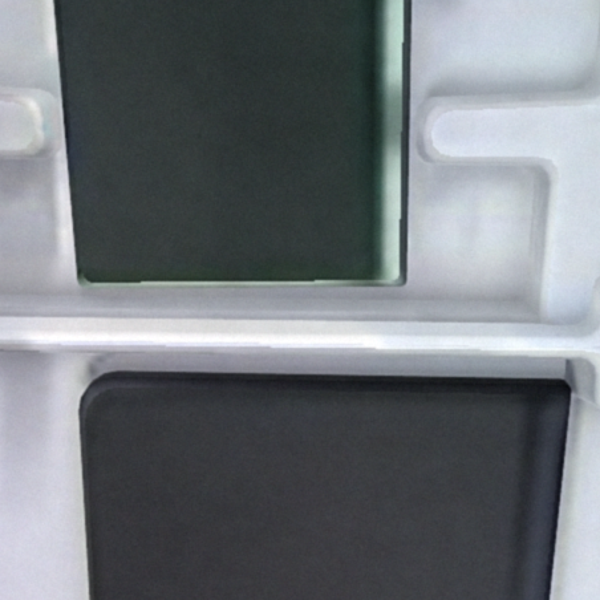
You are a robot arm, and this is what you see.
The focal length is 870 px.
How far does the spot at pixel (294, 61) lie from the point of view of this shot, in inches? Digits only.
4.2
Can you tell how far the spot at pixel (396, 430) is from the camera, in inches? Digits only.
4.6
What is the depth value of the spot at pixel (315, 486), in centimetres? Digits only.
12.0
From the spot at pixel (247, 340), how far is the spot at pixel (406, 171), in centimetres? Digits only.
2.9
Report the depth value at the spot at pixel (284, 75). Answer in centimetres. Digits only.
10.7
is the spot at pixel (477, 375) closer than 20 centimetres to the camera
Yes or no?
Yes
